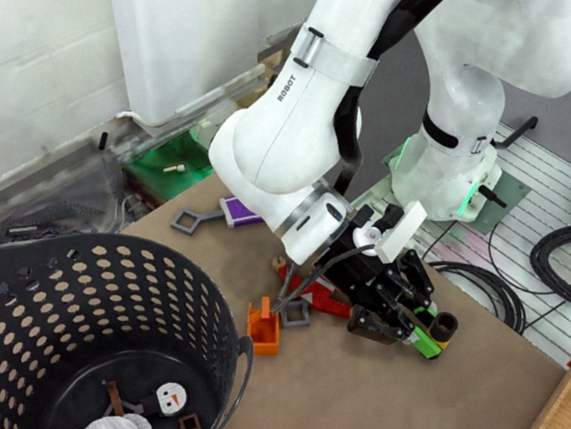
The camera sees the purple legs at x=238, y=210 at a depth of 31.4 inches.
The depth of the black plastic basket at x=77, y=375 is 25.0 inches.
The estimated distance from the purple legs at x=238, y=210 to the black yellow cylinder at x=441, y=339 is 12.7 inches.
